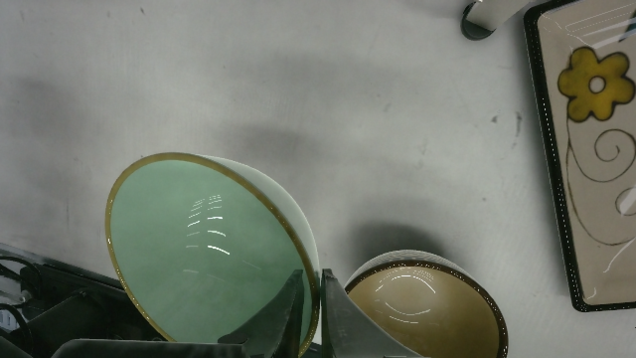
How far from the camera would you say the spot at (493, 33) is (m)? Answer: 0.211 m, roughly.
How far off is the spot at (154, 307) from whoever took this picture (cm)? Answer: Looks like 17.3 cm.
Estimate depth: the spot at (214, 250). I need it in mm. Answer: Approximately 197 mm.
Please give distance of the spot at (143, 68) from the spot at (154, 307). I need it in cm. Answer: Roughly 21.2 cm in a straight line.
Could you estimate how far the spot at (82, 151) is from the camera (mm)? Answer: 303 mm from the camera.
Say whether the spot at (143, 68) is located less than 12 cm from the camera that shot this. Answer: Nope.
